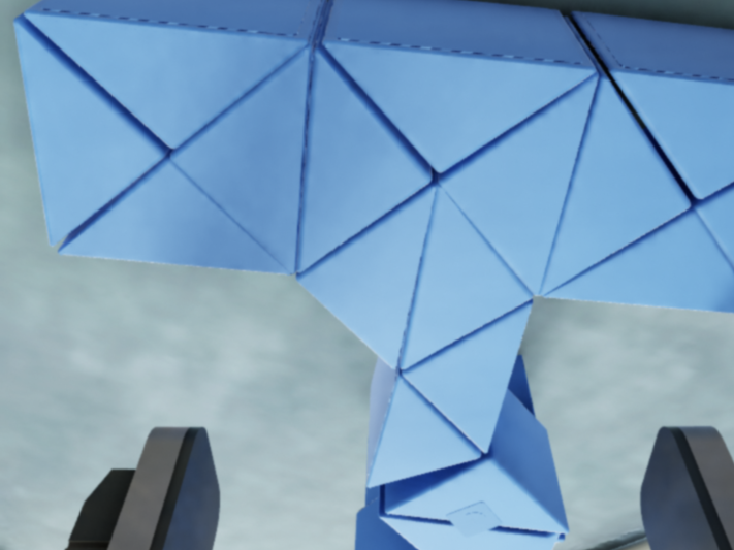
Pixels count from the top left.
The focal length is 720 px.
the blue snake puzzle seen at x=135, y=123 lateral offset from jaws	Left 37mm
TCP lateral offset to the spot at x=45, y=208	Left 50mm
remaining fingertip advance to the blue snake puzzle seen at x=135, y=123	9mm
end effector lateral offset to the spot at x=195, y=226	Left 31mm
